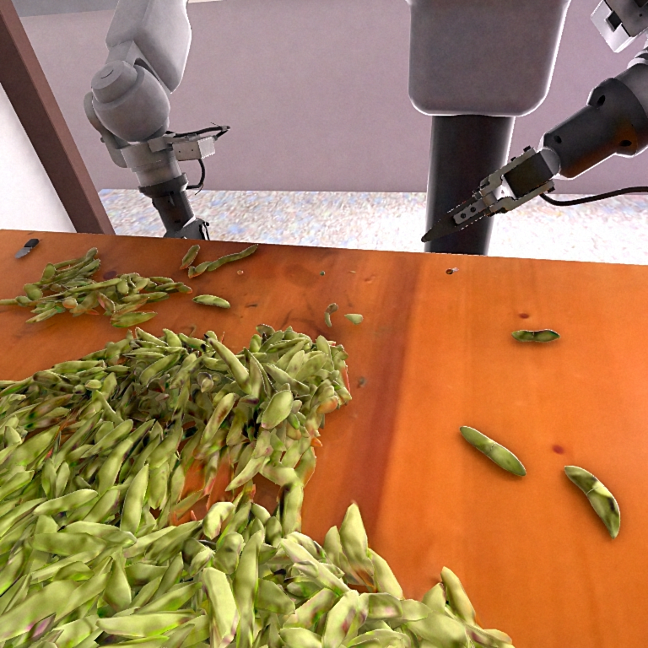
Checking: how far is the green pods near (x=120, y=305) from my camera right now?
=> I'd say 48.3 centimeters.
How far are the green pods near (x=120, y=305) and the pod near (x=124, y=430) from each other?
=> I'd say 17.9 centimeters.
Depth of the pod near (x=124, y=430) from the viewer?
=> It's 34.7 centimeters away.
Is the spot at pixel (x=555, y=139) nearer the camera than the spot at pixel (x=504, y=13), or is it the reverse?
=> The spot at pixel (x=555, y=139), by the look of it.
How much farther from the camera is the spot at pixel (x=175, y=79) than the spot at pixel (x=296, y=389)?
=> Just about 32.6 centimeters.
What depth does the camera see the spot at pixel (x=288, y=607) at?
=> Roughly 22.3 centimeters from the viewpoint.
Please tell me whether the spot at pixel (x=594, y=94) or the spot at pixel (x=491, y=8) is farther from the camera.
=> It's the spot at pixel (x=491, y=8).
